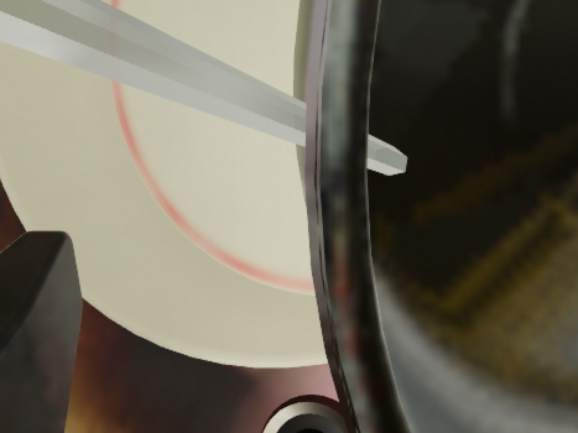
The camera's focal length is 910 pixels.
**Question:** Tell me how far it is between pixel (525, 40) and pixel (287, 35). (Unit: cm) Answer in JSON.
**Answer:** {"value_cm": 8.3}

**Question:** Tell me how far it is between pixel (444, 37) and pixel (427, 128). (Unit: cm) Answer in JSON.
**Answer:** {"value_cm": 1.9}

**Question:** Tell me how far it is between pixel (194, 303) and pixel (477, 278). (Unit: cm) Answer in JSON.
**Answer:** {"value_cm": 9.8}

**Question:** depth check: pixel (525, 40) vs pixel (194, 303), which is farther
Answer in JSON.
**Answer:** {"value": "pixel (194, 303)"}

